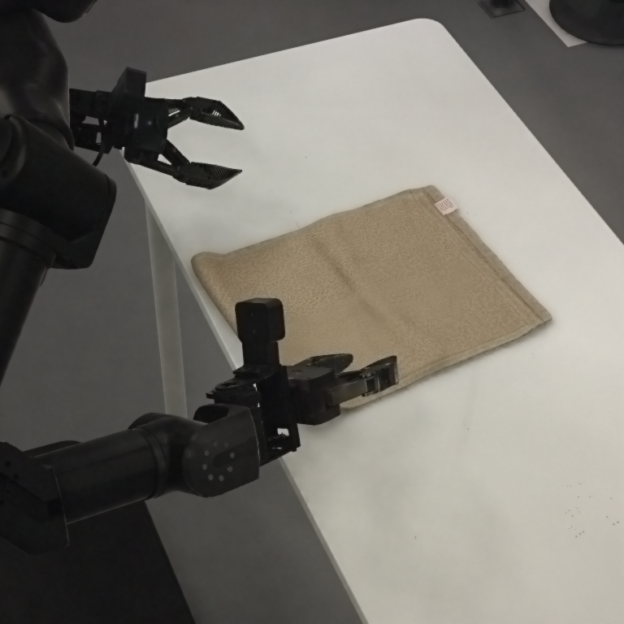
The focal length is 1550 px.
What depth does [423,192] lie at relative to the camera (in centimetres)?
230.7

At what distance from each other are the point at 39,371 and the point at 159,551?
80.4 centimetres

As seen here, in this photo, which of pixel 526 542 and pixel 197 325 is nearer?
pixel 526 542

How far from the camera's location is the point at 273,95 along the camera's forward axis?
2.48 metres

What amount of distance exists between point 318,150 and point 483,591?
0.83 m

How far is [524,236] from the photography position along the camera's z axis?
2243mm

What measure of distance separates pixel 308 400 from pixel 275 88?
0.87 metres

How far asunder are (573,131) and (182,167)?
5.841ft

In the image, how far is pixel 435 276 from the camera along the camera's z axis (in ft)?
7.09

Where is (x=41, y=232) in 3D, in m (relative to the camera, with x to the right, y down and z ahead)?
(-0.260, -0.076, 1.498)

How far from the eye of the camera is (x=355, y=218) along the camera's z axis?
224.8cm

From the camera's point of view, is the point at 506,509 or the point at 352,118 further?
the point at 352,118

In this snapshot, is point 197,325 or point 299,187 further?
point 197,325

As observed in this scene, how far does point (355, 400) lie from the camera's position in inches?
79.01

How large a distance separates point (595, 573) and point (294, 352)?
0.49 meters

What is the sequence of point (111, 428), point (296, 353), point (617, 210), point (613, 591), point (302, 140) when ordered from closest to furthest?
point (613, 591) → point (296, 353) → point (302, 140) → point (111, 428) → point (617, 210)

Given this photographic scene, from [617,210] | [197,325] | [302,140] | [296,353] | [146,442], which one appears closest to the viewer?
[146,442]

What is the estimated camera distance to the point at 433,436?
6.472 ft

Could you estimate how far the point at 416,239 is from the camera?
222.1cm

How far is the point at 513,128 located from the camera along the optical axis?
2.42 metres

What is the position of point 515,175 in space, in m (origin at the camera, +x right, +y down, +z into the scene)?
(0.307, -0.206, 2.342)

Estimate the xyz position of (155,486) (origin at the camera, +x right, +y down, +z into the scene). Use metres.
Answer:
(-0.161, 0.180, 1.603)

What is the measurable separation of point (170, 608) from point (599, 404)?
0.75 meters
